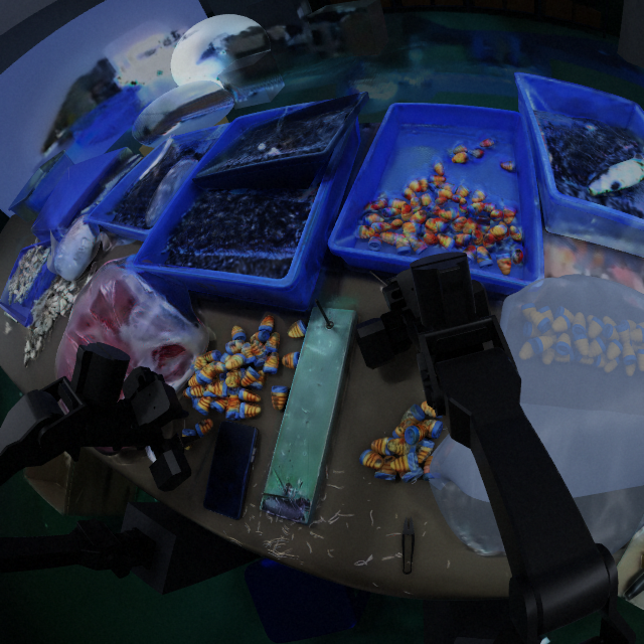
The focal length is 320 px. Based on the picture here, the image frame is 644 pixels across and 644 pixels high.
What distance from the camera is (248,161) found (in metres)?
0.653

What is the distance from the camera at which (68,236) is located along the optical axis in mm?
797

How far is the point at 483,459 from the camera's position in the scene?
17.7cm

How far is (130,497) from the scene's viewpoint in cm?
116.6

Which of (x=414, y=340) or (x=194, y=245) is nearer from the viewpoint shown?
(x=414, y=340)

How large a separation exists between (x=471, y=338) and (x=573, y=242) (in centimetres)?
43.8

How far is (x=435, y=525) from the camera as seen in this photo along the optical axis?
1.176 ft

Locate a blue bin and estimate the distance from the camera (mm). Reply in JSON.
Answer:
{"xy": [574, 224], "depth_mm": 441}

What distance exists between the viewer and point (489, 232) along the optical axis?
1.632 feet

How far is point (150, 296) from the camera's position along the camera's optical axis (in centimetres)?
53.3

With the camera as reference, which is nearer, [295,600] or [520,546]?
[520,546]

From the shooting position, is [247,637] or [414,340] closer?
[414,340]

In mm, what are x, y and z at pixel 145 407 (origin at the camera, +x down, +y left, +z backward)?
(109, 226, -362)

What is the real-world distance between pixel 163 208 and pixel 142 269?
0.596ft

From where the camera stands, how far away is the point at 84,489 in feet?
3.027

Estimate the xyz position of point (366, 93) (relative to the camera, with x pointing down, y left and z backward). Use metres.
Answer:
(-0.473, -0.093, -0.547)

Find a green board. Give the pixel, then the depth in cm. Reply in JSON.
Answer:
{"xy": [327, 325], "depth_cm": 50.8}

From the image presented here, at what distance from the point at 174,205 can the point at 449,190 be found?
0.594 meters
